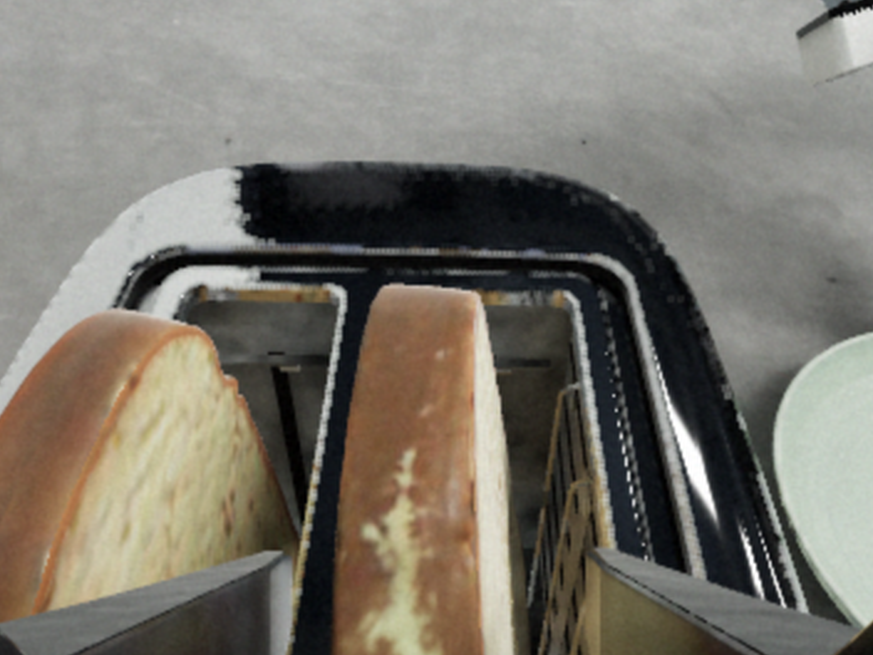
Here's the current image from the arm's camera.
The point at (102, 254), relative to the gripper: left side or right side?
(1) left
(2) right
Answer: 1
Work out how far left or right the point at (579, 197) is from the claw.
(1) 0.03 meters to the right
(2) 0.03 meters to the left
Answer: 1
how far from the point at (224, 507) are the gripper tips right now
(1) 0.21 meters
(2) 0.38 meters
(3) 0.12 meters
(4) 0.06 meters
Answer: 4
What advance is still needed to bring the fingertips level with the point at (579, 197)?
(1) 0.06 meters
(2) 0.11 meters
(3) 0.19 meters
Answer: 2
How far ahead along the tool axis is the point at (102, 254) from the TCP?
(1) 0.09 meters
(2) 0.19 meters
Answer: 1
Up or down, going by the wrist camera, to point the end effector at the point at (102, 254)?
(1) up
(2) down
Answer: 1
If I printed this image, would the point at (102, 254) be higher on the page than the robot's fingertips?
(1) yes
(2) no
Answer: 1
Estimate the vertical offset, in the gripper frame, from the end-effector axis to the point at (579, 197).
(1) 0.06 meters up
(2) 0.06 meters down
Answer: 1
